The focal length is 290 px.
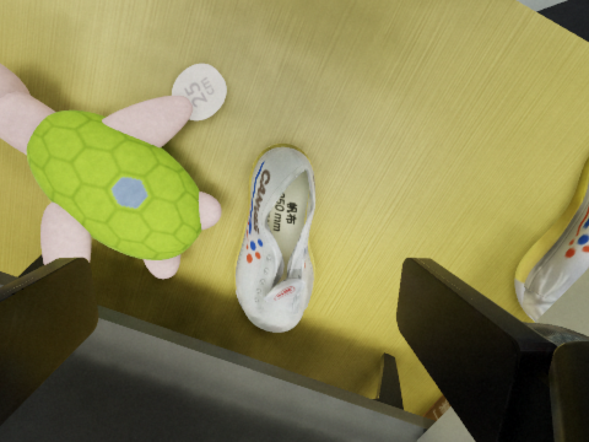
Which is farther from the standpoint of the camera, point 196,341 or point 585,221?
point 585,221

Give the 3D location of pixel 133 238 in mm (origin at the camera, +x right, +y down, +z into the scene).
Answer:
(-151, 16, 253)

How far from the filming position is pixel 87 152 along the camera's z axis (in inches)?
9.02

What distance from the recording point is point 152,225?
0.825 feet

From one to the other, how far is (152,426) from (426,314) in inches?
14.38

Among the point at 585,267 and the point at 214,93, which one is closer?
the point at 214,93

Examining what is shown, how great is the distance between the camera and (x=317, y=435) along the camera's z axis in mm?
320

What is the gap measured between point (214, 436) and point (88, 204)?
0.922ft

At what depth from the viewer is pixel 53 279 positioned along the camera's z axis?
61 millimetres

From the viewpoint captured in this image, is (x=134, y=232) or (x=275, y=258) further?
(x=275, y=258)

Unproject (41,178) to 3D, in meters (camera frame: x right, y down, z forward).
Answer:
(-0.225, -0.038, 0.235)

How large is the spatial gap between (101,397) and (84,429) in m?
0.058

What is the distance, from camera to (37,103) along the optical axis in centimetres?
24.2

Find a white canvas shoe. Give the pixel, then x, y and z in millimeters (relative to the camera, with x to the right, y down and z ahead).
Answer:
[258, 281], at (-44, 69, 325)

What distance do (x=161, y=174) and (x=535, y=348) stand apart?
0.886 feet

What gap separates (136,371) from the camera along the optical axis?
10.90 inches

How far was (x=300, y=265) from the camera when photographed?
0.310 meters

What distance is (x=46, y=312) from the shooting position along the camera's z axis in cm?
5.8
